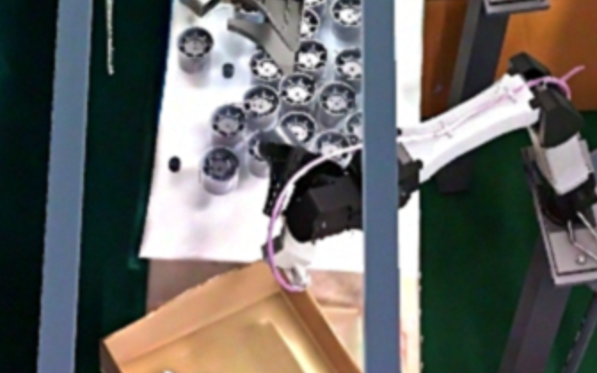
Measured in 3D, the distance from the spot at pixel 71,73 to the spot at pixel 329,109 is 141 centimetres.
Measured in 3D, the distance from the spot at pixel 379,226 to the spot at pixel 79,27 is 34 centimetres.
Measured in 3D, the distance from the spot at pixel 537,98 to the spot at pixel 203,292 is 57 centimetres.
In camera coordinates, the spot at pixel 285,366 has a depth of 355 centimetres.
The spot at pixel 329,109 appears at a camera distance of 371 centimetres.
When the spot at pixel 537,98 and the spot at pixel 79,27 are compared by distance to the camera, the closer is the spot at pixel 79,27.
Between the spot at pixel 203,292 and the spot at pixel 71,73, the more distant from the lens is the spot at pixel 203,292.
